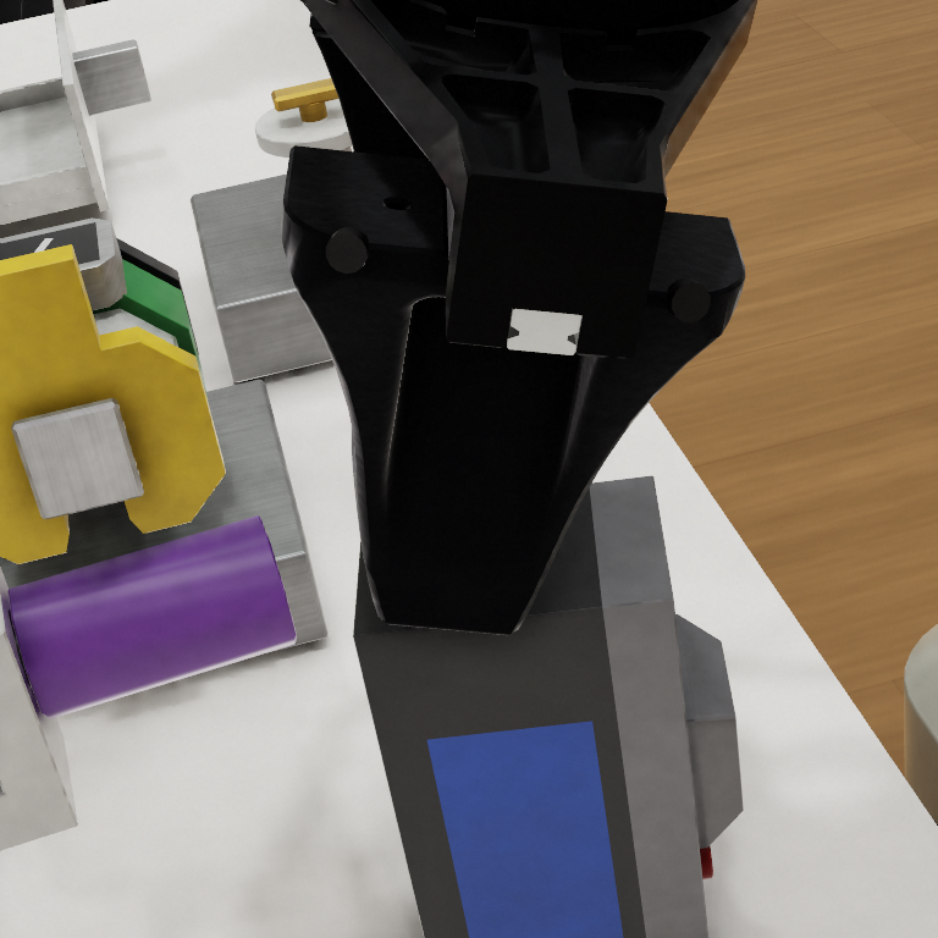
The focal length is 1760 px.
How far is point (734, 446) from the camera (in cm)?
175.8
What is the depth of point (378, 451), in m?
0.231
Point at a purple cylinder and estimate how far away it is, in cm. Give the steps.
Pixel: (81, 654)
Opposite edges: (131, 553), (169, 682)
Size in pixels = √((169 - 131)² + (682 - 553)²) = 134 px
Physical size ≈ 1.7 cm
Depth = focal length · physical size / size in pixels = 1760 · 1.7 / 134 = 22.3 cm
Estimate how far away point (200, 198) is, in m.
0.566
